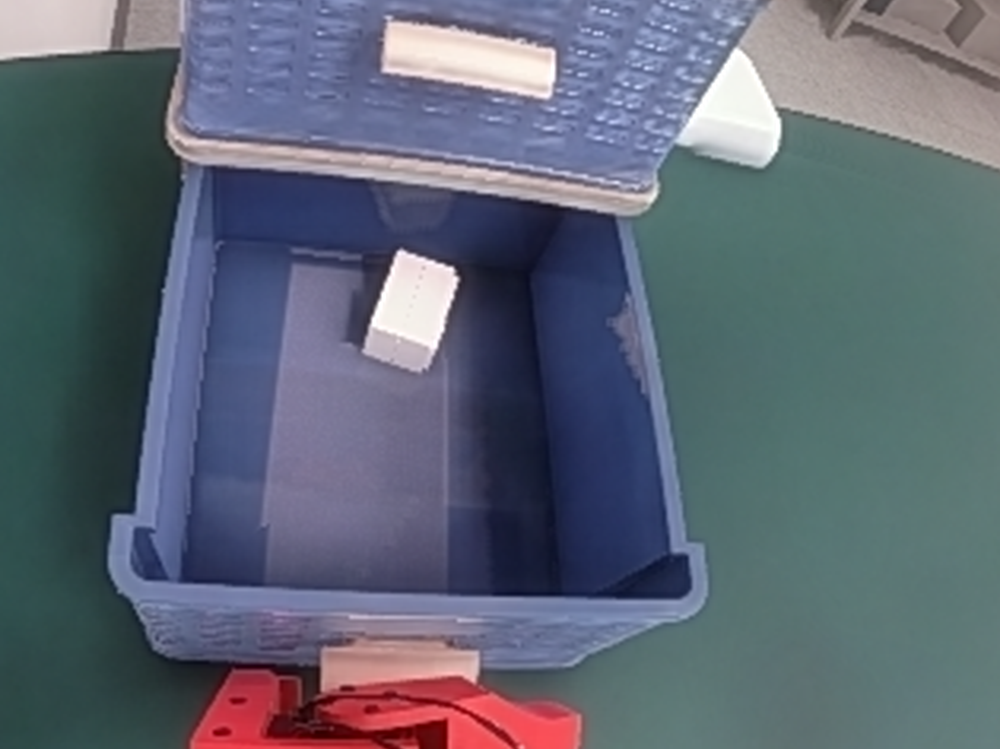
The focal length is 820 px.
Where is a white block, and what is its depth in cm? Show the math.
Position in the image: (407, 293)
Endpoints: (394, 364), (429, 260)
Size in the image = sqrt((429 - 394)^2 + (364 - 260)^2) = 110 px
Actual size: about 3.5 cm
Depth = focal length * actual size / size in the image = 820 * 3.5 / 110 = 26.1 cm
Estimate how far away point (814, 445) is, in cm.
28.2
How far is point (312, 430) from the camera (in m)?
0.236
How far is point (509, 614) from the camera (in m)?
0.156
